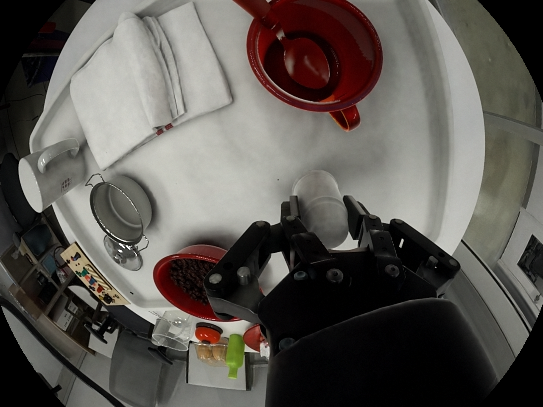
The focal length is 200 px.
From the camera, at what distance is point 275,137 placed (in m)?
0.202

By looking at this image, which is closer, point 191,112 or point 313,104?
point 313,104

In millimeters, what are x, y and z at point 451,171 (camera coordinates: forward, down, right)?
(186, -43, 238)

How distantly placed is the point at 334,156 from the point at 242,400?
1.357 m

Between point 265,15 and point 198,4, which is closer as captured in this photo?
point 265,15

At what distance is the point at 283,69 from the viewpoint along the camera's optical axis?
0.543ft

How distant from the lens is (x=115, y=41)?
0.112 meters

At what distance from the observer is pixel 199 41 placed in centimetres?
14.7

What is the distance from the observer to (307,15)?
0.108 m

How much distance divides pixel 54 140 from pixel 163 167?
10.04 inches

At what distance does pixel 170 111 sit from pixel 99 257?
0.346 m

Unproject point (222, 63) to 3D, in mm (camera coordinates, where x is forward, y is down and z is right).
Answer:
(163, -141, -49)

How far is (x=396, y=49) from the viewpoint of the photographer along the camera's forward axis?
0.472 feet

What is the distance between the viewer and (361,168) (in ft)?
0.707

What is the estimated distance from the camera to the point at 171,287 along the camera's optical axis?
0.886 ft

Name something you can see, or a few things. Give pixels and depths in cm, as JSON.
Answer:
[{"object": "white folded cloth", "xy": [126, 107], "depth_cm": 16.3}, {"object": "white mug", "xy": [47, 173], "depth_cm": 13.7}, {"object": "silver pot", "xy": [116, 209], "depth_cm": 24.6}, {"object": "green bottle", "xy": [233, 357], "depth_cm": 36.4}]

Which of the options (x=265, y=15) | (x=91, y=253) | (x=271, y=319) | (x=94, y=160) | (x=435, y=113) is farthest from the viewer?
(x=91, y=253)

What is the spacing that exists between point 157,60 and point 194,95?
58mm
